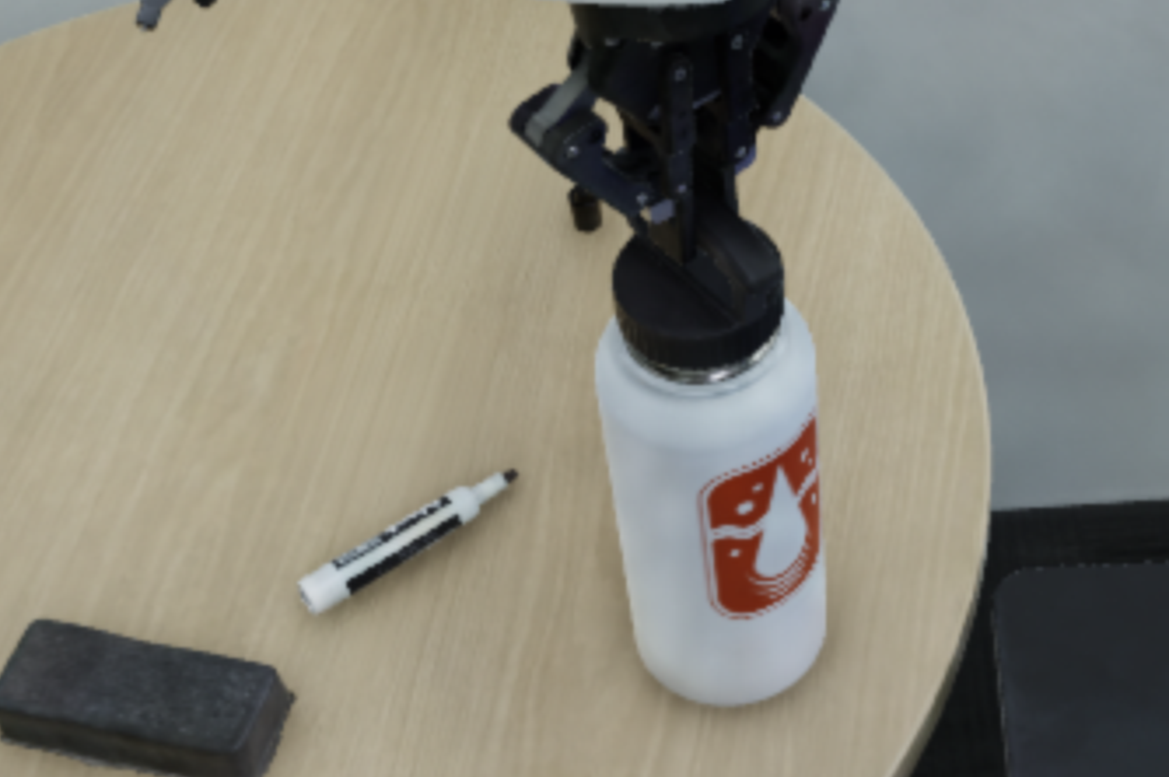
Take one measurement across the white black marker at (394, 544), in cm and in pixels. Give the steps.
Physical size ≈ 12.0 cm
Edge pixels: (304, 599), (517, 472)
Size in pixels = √((517 − 304)² + (599 − 472)²) = 248 px
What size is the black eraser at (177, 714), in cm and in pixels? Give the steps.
Physical size ≈ 12.9 cm
Edge pixels: (0, 677), (279, 736)
Size in pixels = √((279 − 0)² + (736 − 677)²) = 285 px
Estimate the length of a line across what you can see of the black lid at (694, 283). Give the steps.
Physical size ≈ 7.1 cm
Edge pixels: (619, 331), (769, 236)
Size in pixels = √((769 − 619)² + (331 − 236)²) = 178 px
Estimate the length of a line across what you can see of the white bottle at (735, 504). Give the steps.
Physical size ≈ 8.8 cm
Edge pixels: (616, 516), (822, 496)
Size in pixels = √((822 − 616)² + (516 − 496)²) = 207 px
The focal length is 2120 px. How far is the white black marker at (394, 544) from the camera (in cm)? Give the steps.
Depth = focal length × physical size / size in pixels = 2120 × 12.0 / 248 = 102.6 cm
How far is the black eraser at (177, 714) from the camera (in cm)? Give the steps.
Depth = focal length × physical size / size in pixels = 2120 × 12.9 / 285 = 96.0 cm
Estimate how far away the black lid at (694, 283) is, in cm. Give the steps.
Depth = focal length × physical size / size in pixels = 2120 × 7.1 / 178 = 84.6 cm
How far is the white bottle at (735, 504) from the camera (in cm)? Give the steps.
Depth = focal length × physical size / size in pixels = 2120 × 8.8 / 207 = 90.1 cm
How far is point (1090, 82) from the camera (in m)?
1.516
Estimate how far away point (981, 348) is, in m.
1.724
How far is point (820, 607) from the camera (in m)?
0.970
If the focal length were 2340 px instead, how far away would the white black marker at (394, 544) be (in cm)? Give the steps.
Depth = focal length × physical size / size in pixels = 2340 × 12.0 / 248 = 113.2 cm
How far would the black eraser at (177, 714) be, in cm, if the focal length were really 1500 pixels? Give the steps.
Depth = focal length × physical size / size in pixels = 1500 × 12.9 / 285 = 67.9 cm
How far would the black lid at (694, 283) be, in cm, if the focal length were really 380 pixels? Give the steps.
Depth = focal length × physical size / size in pixels = 380 × 7.1 / 178 = 15.2 cm
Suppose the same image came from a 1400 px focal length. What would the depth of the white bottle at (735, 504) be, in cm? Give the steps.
Depth = focal length × physical size / size in pixels = 1400 × 8.8 / 207 = 59.5 cm
